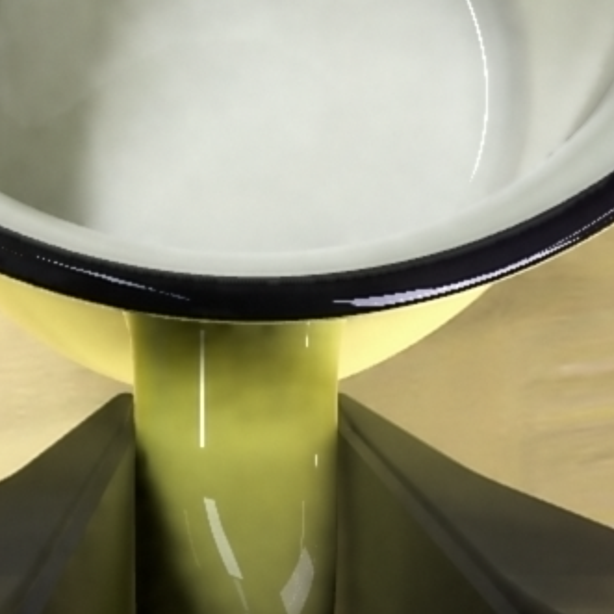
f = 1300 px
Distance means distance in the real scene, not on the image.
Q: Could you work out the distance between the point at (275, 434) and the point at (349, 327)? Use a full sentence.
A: The distance from the point at (275, 434) to the point at (349, 327) is 2.4cm.
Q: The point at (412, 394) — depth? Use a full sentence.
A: The distance between the camera and the point at (412, 394) comes out to 22.3cm.
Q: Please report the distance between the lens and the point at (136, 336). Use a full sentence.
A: The camera is separated from the point at (136, 336) by 10.2cm.
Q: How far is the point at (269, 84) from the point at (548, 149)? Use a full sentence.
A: The distance from the point at (269, 84) to the point at (548, 149) is 4.0cm.
